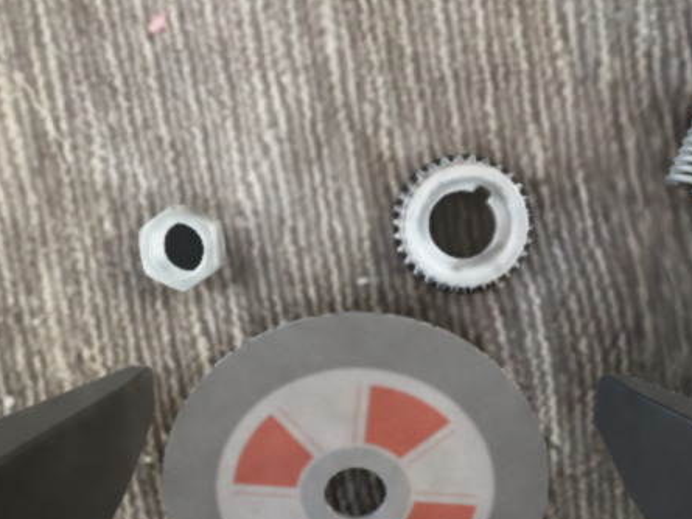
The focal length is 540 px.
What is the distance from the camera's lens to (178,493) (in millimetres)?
137

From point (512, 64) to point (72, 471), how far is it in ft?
0.416

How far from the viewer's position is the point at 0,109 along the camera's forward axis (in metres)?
0.136

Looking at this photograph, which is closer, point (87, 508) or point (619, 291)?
point (87, 508)

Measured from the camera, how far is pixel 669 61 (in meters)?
0.133

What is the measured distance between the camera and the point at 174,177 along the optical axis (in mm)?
140

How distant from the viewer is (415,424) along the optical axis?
133 millimetres

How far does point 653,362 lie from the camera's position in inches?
5.20

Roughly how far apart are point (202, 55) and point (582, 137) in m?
0.097

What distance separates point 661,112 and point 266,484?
0.135m

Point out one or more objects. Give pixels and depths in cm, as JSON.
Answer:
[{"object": "small silver gear ring", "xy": [465, 208], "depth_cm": 13.3}, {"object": "grey steel nut", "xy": [179, 232], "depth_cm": 13.9}]

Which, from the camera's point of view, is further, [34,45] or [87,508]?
[34,45]

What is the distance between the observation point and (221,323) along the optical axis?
0.463ft

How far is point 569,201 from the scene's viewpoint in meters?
0.138

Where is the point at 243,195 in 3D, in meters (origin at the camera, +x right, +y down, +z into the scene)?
(-0.026, -0.017, 0.138)

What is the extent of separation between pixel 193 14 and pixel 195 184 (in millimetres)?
42

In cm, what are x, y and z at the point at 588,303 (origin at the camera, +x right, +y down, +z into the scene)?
(5.9, 1.1, 13.2)
